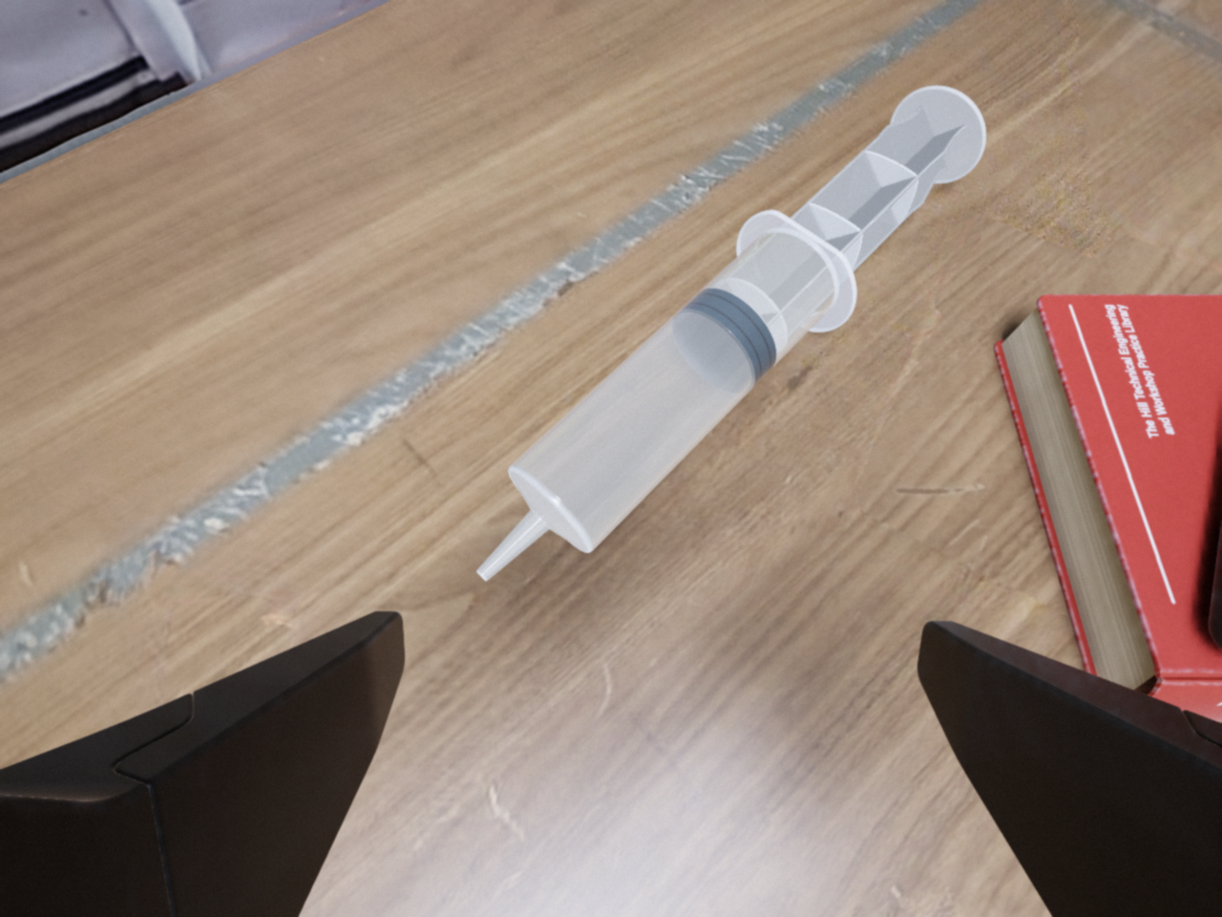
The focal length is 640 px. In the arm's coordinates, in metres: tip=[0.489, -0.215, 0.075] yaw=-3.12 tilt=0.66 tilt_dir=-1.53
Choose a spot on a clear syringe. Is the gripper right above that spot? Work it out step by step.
Clear syringe: pixel (636, 415)
Spot straight below the gripper: (635, 700)
Error right in the image: about -0.001 m
Error up in the image: about 0.099 m
Image right, in the arm's axes = (cos(yaw), sin(yaw)) = (cos(-3.12), sin(-3.12)) = (-1.000, -0.022)
Image up, in the arm's axes = (-sin(yaw), cos(yaw)) = (0.022, -1.000)
Move = error right * image right + error up * image up = -0.001 * (-1.000, -0.022) + 0.099 * (0.022, -1.000) = (0.003, -0.099) m
New position = tip + move = (0.489, -0.215) + (0.003, -0.099) = (0.492, -0.314) m
Length of the move = sqrt(0.003^2 + (-0.099)^2) = 0.099 m
Lined up (within 0.02 m)? 0.099 >= 0.02, so no
